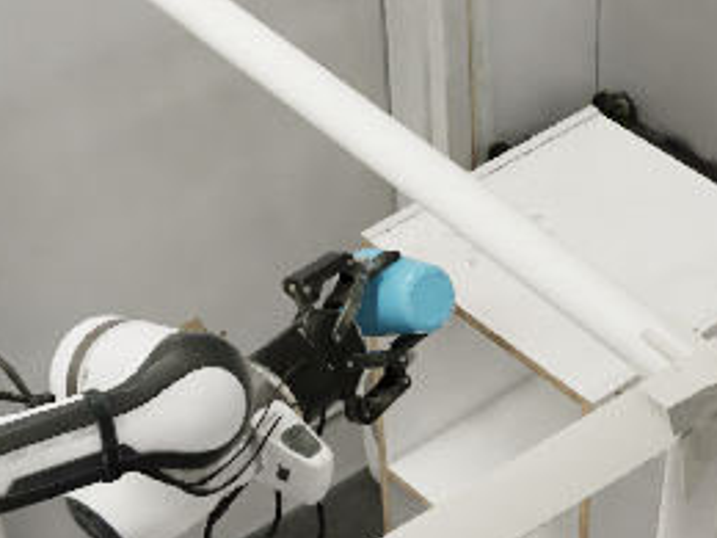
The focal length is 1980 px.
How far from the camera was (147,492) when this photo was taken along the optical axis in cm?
148.9

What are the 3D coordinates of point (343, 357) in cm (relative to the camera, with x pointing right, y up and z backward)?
(-1.2, -7.3, -162.6)

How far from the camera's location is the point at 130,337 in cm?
145.3

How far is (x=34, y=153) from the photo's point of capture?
2.930 metres

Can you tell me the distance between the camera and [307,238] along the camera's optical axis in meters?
3.377

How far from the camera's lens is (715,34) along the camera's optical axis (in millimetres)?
3107

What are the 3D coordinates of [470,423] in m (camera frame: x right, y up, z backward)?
(0.118, -0.163, -2.075)

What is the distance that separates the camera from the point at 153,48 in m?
2.970

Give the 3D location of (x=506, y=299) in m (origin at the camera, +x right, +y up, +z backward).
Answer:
(0.132, -0.027, -1.767)

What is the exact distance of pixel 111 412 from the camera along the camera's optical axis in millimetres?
1375

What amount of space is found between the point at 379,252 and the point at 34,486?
44.0 centimetres

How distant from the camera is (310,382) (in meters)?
1.577

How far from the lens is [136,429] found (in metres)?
1.388
